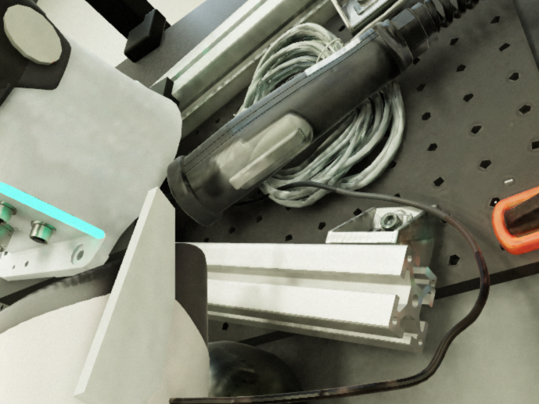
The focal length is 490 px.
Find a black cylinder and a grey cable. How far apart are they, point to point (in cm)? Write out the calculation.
Black cylinder: at (239, 144), depth ~ 30.2 cm
Grey cable: at (355, 134), depth ~ 30.3 cm
Difference in the image plane ~ 7.2 cm
Depth difference = 30.3 - 30.2 = 0.1 cm
Total distance = sqrt(difference in the image plane**2 + depth difference**2) = sqrt(7.2**2 + 0.1**2) = 7.2 cm
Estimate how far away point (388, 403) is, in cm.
24.7
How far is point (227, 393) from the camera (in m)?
0.24
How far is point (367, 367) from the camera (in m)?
0.26
